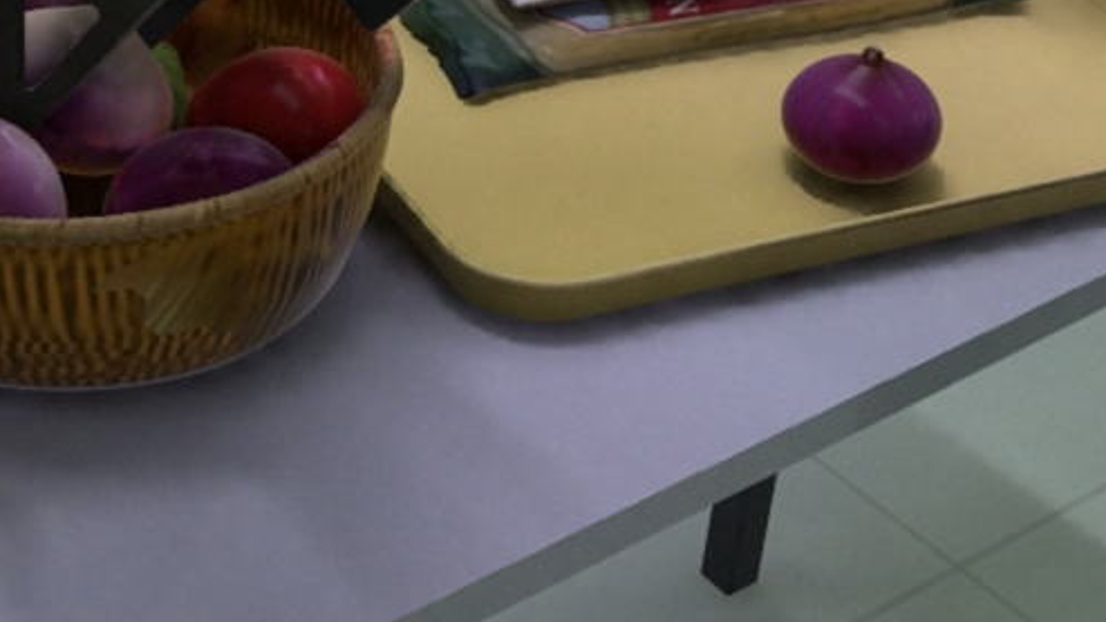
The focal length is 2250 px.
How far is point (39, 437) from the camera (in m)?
0.772
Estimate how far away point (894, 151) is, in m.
0.946
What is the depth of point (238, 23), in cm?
95.3
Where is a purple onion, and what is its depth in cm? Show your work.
Location: (829, 130)
Endpoints: (785, 136), (936, 100)
Apparent size = √((936 − 785)² + (136 − 100)²) = 155 px
Real size ≈ 6.7 cm
Distance = focal length × real size / apparent size = 2250 × 6.7 / 155 = 97.3 cm
